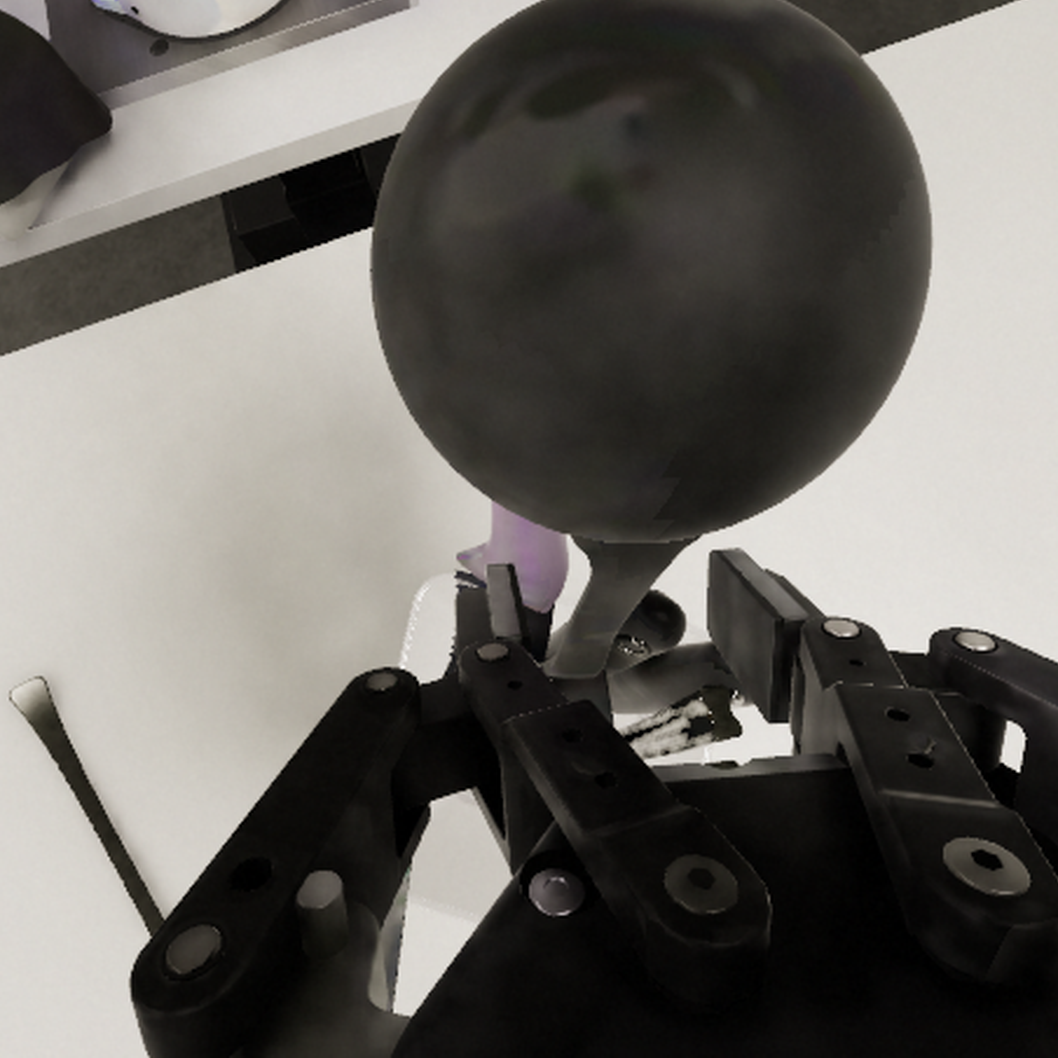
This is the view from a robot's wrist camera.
**Question:** I'd like the distance from the camera to the black ladle at x=544, y=246.
**Answer:** 3.6 in

**Question:** Before I do anything, I need to know how wide the black ladle at x=544, y=246 is.
**Answer:** 3.2 in

